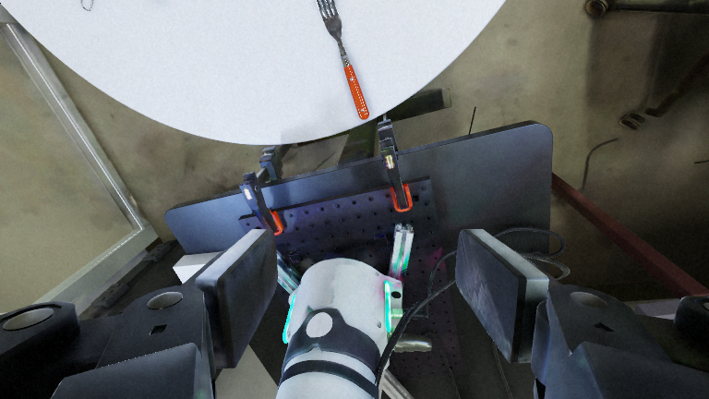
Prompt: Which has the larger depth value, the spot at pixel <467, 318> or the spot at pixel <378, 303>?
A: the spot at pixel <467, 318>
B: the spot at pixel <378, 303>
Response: A

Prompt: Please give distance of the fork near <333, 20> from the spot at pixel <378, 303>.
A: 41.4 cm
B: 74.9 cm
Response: A

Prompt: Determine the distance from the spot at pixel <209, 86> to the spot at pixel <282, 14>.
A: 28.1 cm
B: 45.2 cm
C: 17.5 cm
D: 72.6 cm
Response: C

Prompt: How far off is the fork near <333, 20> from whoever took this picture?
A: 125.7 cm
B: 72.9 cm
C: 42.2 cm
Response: C

